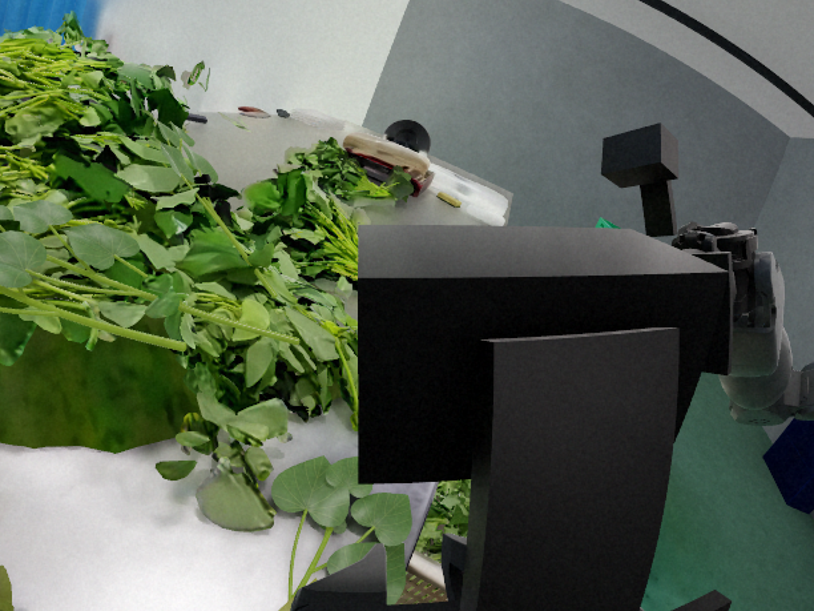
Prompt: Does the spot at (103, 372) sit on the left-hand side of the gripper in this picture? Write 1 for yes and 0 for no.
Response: 1

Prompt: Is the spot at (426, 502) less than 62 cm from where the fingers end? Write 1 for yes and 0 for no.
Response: 1

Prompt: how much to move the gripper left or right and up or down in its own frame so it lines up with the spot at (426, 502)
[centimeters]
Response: 4.5 cm right, then 9.1 cm down

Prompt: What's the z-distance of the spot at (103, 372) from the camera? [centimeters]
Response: 30.0 cm

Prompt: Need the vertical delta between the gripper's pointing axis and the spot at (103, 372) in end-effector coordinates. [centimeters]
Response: 4.1 cm up

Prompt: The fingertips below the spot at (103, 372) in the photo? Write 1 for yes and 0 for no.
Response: 1

